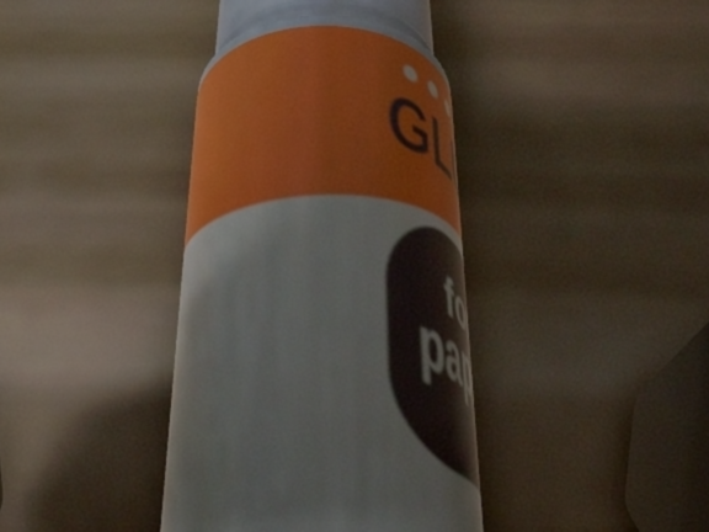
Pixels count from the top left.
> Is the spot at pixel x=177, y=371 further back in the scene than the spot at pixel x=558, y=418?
No
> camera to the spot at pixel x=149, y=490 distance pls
103 mm
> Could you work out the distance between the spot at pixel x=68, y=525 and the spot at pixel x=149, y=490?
9 mm
